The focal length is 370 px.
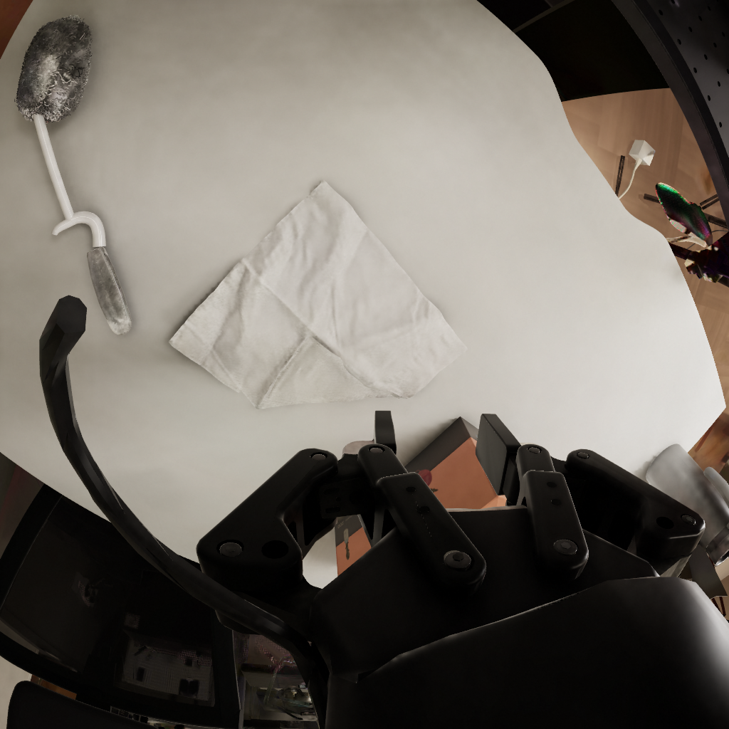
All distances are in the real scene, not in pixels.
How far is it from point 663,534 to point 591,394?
1.351 ft

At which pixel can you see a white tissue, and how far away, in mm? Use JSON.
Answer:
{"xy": [324, 265], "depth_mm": 308}

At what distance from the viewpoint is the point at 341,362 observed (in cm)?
35.3

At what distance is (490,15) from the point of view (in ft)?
0.683

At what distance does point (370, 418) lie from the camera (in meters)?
0.397

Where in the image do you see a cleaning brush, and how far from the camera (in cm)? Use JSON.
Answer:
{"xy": [47, 93], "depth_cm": 16.2}

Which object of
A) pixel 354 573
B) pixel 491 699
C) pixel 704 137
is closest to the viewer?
pixel 491 699

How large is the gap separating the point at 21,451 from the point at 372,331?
0.546 metres

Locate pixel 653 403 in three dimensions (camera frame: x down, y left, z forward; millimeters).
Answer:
(59, -440, 446)

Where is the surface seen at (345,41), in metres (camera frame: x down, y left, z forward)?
(-0.258, 0.015, 0.219)

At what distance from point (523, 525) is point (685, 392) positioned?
0.607 metres

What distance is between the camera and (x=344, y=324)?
0.340m

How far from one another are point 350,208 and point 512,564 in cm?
28.0

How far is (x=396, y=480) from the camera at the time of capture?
3.74 inches

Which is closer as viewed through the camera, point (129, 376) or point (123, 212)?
point (123, 212)

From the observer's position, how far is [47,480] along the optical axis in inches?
16.07

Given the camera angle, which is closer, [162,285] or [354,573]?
[354,573]

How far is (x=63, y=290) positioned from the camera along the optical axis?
287 millimetres

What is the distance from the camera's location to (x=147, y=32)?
0.613ft
